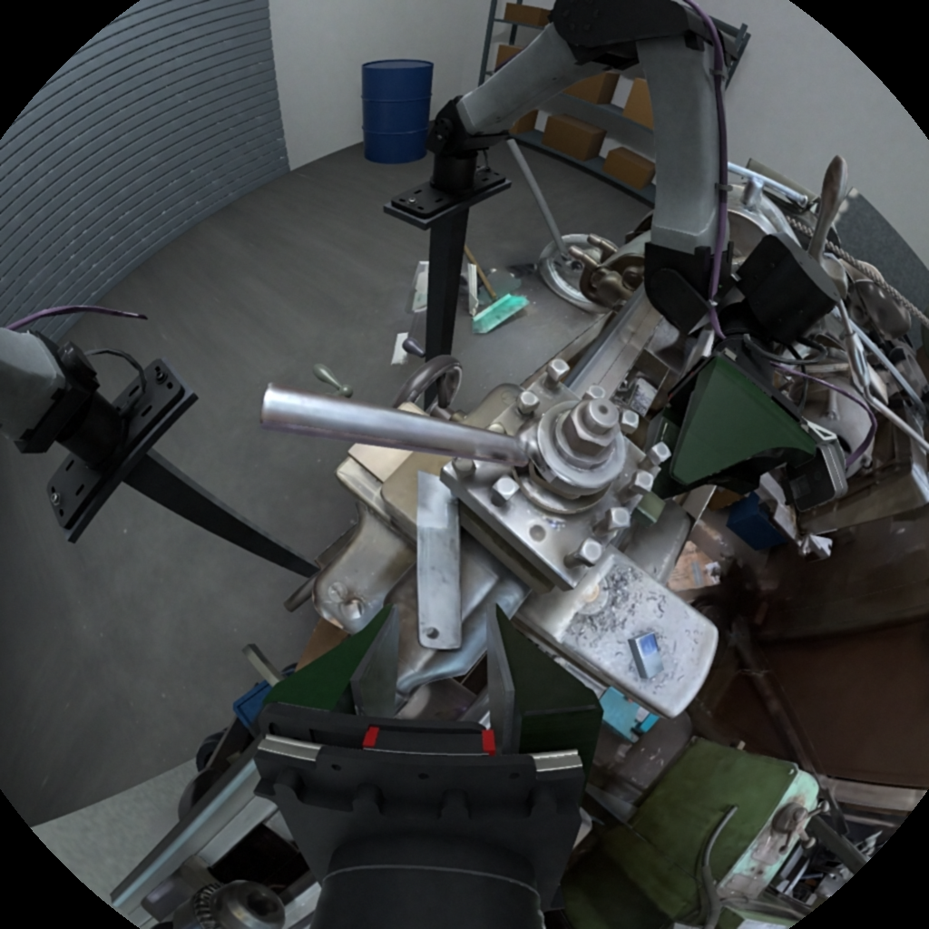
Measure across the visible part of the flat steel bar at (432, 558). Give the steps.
Physical span ≈ 2.2 cm
Endpoints: (416, 558), (460, 558)
Span in pixels = 460 - 416 = 44 px
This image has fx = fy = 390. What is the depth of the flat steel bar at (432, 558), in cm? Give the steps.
Distance from the camera = focal length × physical span / span in pixels = 390 × 2.2 / 44 = 19.5 cm
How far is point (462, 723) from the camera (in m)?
0.082
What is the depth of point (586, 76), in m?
0.227
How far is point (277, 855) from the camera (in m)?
0.233
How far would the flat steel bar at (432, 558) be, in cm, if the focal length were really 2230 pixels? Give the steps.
Distance from the camera = focal length × physical span / span in pixels = 2230 × 2.2 / 44 = 111.5 cm
